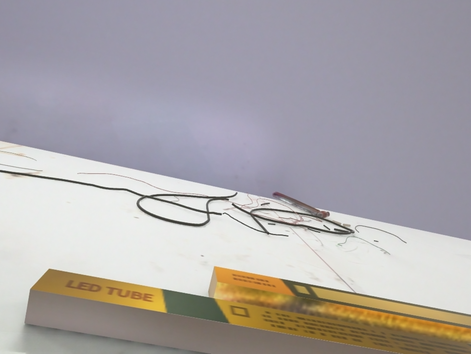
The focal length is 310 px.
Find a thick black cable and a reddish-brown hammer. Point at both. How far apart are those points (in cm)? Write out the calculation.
Thick black cable: at (261, 217), depth ≈ 101.9 cm
Reddish-brown hammer: at (279, 196), depth ≈ 144.0 cm
Offset across the image ≈ 16.7 cm
Depth offset = 144.0 − 101.9 = 42.1 cm
Total distance = √(offset across the image² + depth offset²) = √(16.7² + 42.1²) = 45.3 cm
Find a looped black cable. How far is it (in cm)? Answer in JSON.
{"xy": [157, 217], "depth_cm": 79.6}
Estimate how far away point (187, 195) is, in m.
1.091
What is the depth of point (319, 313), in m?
0.462
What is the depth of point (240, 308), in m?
0.395
